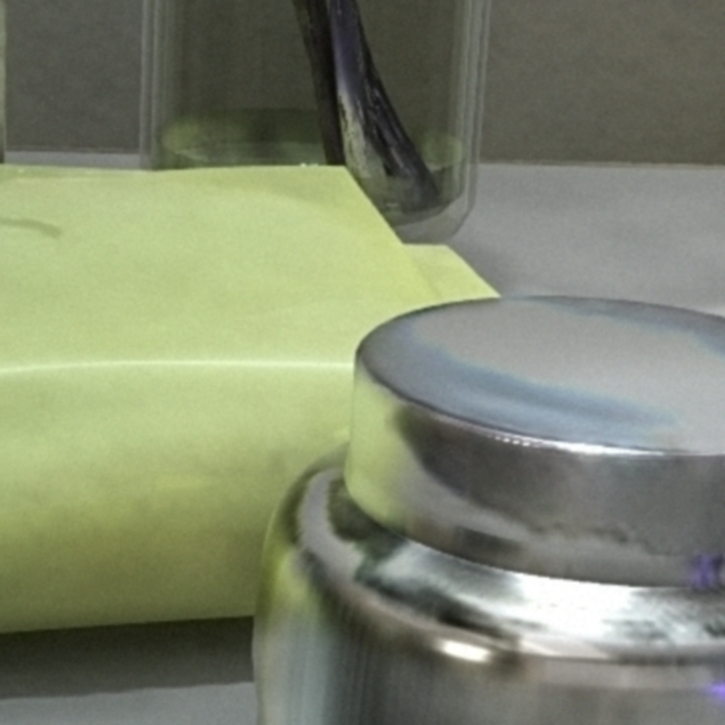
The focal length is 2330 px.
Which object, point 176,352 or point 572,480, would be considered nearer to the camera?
point 572,480

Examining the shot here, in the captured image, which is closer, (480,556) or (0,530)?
(480,556)

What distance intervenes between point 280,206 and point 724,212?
0.189 m

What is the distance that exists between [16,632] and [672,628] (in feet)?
0.404

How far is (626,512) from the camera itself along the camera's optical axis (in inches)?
9.84

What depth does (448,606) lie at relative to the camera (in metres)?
0.252

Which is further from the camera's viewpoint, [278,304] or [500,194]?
[500,194]

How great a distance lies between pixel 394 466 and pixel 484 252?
0.992ft

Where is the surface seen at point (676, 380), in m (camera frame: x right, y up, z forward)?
(0.037, -0.002, 0.272)

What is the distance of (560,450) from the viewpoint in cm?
24.9

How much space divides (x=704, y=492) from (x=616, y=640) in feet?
0.061

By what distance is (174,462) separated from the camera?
0.327 meters

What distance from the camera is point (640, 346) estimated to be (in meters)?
0.284

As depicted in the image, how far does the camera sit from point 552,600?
0.251m

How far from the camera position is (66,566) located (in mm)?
320

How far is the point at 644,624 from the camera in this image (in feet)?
0.815

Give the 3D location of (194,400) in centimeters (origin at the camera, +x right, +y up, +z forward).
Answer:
(-2.4, -0.5, 33.7)
